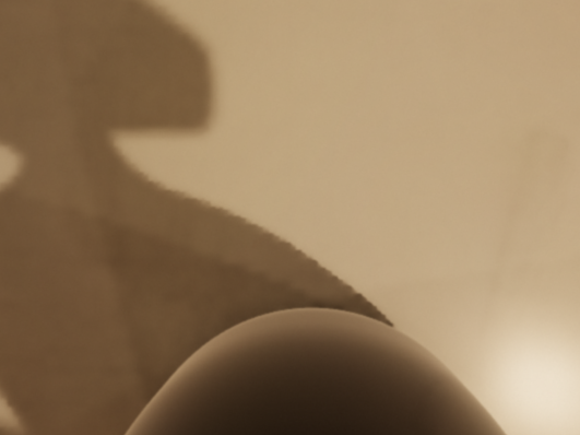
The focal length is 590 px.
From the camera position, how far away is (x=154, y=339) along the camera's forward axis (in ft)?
0.99

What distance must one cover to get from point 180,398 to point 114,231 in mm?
148

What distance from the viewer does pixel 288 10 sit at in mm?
299

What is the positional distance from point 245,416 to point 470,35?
0.23 meters

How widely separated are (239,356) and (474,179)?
16.9cm

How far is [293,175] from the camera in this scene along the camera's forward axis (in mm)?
301

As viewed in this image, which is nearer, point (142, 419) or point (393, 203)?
point (142, 419)

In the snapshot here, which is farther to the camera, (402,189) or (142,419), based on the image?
(402,189)

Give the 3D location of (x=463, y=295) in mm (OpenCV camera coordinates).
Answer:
(88, 40, 302)

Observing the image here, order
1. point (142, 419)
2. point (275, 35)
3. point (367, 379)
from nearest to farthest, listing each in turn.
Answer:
1. point (367, 379)
2. point (142, 419)
3. point (275, 35)

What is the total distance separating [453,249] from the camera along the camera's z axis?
0.990 feet

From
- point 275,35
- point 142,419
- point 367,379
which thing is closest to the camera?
point 367,379

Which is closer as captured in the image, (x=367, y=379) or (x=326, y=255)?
(x=367, y=379)

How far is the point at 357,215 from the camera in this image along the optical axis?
0.989 feet

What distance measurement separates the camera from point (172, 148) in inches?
11.84

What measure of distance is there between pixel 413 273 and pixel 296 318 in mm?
93

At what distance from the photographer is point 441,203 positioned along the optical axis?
301 mm

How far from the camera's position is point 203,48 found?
0.982ft

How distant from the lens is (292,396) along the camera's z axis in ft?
0.49

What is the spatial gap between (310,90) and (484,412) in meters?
0.18

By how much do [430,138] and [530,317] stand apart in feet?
0.34

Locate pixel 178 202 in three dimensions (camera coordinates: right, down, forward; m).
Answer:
(-0.057, -0.008, 0.301)

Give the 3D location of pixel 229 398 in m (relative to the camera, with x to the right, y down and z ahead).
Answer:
(-0.016, 0.048, 0.157)
